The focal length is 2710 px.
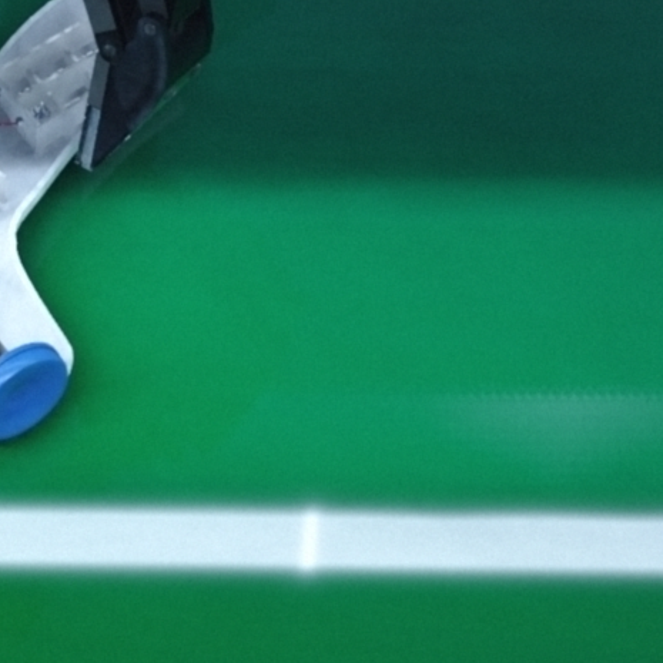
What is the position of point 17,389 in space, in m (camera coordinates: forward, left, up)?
(0.729, 0.085, -0.016)

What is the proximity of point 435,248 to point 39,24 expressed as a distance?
0.14 metres

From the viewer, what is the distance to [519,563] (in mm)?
731

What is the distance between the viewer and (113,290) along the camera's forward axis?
2.530ft

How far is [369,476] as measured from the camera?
0.74 m

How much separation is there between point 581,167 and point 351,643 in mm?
169

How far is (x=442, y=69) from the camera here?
817 millimetres

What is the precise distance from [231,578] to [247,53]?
176 mm

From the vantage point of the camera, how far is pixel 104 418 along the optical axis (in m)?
0.75

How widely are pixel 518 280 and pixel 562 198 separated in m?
0.03

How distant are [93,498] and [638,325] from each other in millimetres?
163

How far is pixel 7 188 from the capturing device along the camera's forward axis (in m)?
0.78

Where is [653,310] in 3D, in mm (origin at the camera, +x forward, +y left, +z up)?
(775, -91, 6)

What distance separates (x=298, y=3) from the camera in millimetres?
828

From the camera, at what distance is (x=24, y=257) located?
77.6 cm

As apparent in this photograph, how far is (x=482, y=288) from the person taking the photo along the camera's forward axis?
0.78m

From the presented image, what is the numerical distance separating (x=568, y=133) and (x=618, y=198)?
27 mm

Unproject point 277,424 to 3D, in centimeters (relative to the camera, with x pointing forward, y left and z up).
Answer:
(75.0, 1.5, -2.6)
